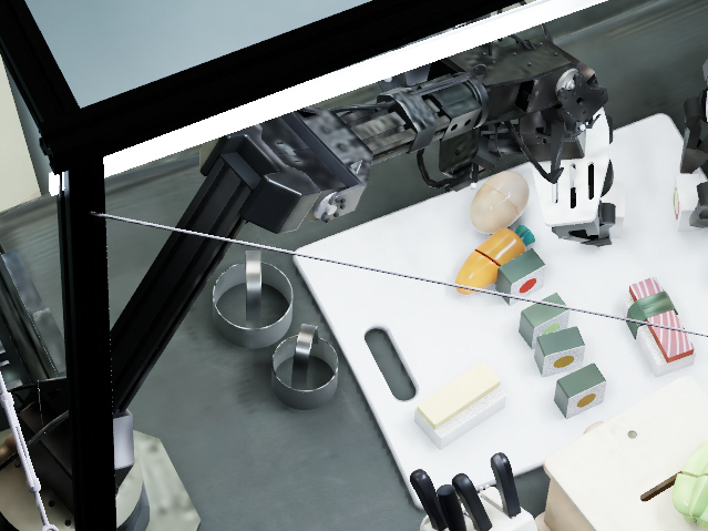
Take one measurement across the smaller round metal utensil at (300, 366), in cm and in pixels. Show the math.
Physical span: about 5.6 cm
Edge pixels: (271, 366), (337, 366)
Span in pixels = 337 - 271 = 66 px
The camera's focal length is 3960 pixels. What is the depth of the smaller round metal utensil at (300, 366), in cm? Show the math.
Distance from the camera = focal length * physical span / span in pixels = 3960 * 5.6 / 66 = 336.0 cm
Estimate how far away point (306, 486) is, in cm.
332.2
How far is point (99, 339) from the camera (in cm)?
214.1
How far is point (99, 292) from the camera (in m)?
2.099
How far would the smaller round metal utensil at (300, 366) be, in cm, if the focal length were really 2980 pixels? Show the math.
Distance from the camera = focal length * physical span / span in pixels = 2980 * 5.6 / 66 = 252.8 cm
